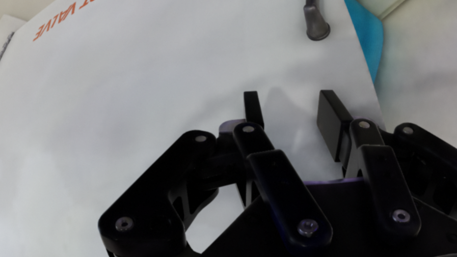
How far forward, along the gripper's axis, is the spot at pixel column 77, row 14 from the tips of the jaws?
30.7 centimetres.
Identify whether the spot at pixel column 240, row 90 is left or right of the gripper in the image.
Left.
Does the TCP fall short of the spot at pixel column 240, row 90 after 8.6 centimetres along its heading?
No.
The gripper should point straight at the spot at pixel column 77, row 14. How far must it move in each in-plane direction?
Left: 25.9 centimetres, up: 0.4 centimetres.
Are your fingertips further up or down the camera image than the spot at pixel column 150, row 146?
Up.
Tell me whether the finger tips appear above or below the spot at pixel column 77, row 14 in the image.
Below.
